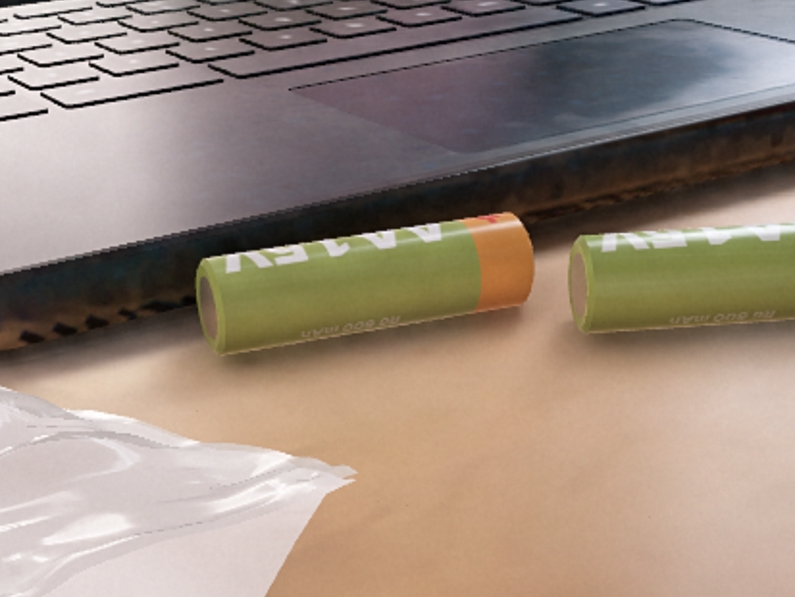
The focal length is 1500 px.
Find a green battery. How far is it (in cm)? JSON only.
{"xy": [678, 278], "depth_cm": 21.6}
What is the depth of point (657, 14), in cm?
35.9
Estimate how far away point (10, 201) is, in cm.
24.7
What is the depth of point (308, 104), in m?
0.296
